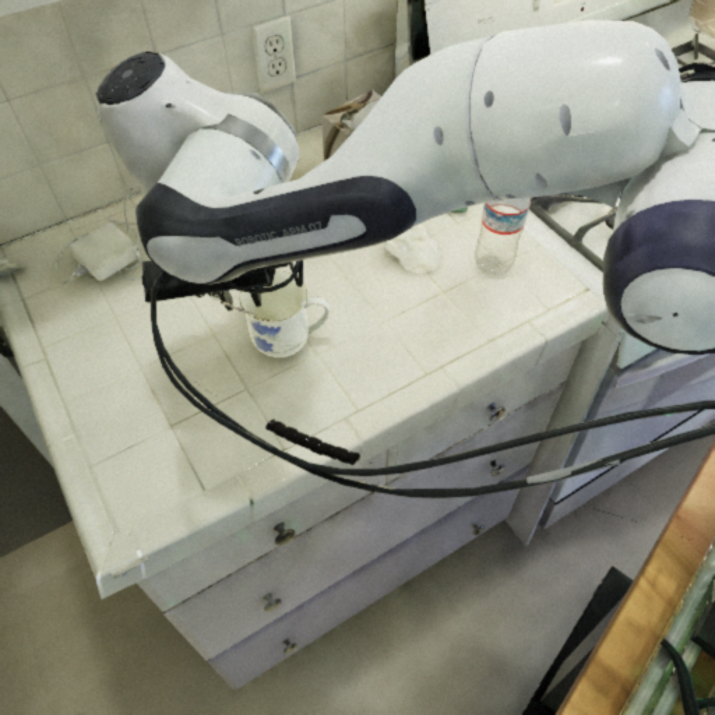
- From the burner grate at <569, 238>, how far is the clear plastic bottle at <497, 259> in m? Digits only.
= 0.164
- Figure out whether the oven bottom drawer at <598, 485> or the burner grate at <569, 238> is nearer the camera.
= burner grate
- How much more distant than the point at <623, 425> is the point at <168, 627> in m? Digits only.
= 0.283
